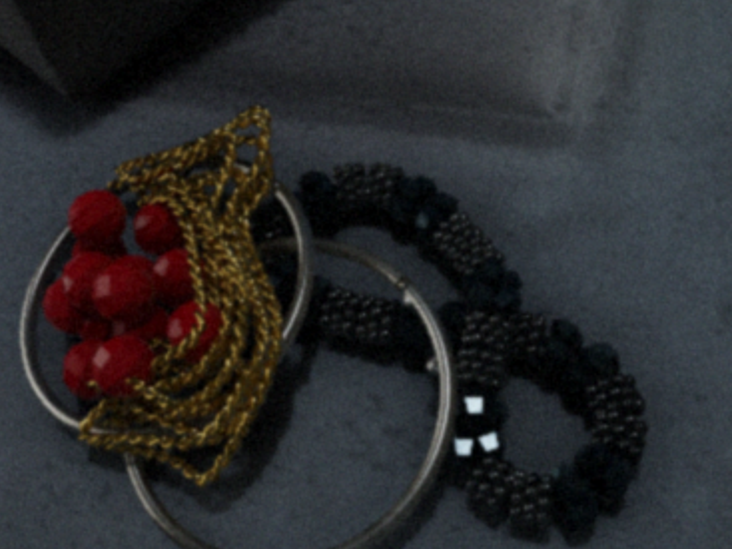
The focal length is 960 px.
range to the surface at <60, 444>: 5.7 inches.
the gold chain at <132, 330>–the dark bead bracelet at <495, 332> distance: 2.1 inches.
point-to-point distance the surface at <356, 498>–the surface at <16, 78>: 4.3 inches.
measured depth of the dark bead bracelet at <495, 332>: 5.4 inches.
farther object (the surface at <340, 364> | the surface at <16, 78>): The surface at <16, 78>.
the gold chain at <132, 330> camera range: 5.4 inches.
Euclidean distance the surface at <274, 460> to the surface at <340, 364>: 0.7 inches.
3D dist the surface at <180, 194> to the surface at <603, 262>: 2.7 inches.
